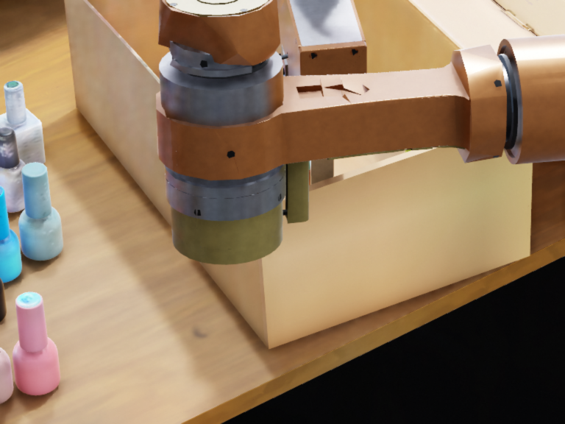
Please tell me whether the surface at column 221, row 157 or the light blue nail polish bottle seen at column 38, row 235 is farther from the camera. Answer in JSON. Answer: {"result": "light blue nail polish bottle seen at column 38, row 235"}
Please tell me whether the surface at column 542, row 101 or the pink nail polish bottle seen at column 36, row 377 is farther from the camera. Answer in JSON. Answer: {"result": "pink nail polish bottle seen at column 36, row 377"}
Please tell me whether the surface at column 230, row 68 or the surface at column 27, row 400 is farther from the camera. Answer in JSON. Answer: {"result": "surface at column 27, row 400"}
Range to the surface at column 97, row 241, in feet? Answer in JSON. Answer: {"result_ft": 5.6}
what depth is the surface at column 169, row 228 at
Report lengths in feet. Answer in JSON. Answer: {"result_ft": 5.7}
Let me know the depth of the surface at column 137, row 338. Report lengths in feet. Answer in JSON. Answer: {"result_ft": 5.3}
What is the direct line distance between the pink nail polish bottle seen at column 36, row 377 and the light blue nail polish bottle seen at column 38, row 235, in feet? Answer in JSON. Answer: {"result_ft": 0.5}
